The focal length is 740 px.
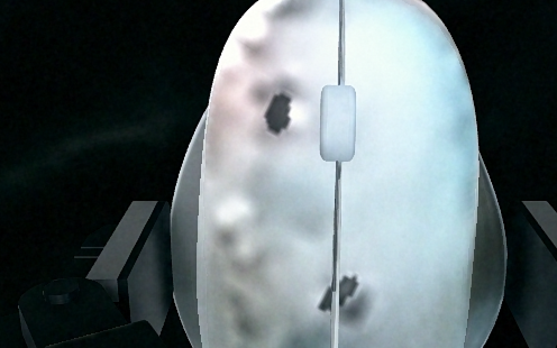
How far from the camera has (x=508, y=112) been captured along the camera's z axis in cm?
16.1

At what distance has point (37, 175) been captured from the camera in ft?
0.560

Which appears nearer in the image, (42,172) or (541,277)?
(541,277)

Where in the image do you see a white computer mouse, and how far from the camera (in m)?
[325, 167], 0.125 m

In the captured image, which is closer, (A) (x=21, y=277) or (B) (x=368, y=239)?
(B) (x=368, y=239)

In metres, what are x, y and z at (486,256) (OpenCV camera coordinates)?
(0.041, 0.016, 0.147)

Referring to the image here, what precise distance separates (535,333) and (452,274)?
20 mm

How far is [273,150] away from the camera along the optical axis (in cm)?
12.6

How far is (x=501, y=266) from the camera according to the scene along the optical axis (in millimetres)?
150

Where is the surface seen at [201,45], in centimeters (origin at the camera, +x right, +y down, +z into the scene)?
(-1.6, -2.7, 15.9)

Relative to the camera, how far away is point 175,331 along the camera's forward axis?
0.600ft

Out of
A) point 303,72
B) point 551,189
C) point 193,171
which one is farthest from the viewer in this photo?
point 551,189

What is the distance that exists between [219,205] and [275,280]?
0.016m

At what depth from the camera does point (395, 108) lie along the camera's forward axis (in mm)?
124

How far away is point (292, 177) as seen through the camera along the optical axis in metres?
0.126

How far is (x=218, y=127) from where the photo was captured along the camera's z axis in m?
0.129

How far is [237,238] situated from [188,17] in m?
0.054

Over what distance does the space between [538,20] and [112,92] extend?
0.304ft
